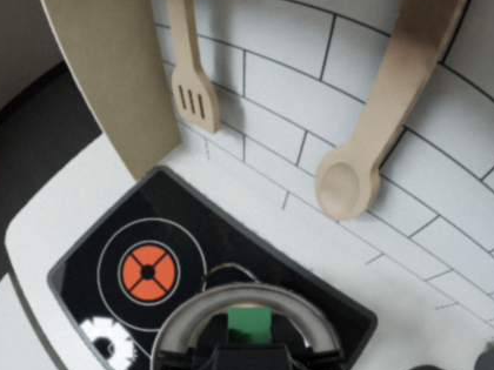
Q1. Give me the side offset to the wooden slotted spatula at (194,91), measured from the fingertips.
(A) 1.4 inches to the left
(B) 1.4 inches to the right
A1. (A) 1.4 inches to the left

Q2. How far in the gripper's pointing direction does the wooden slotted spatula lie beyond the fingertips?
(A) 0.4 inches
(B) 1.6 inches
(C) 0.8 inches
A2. (A) 0.4 inches

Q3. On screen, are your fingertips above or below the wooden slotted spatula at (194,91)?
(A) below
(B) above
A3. (A) below

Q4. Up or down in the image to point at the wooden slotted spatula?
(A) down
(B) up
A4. (B) up

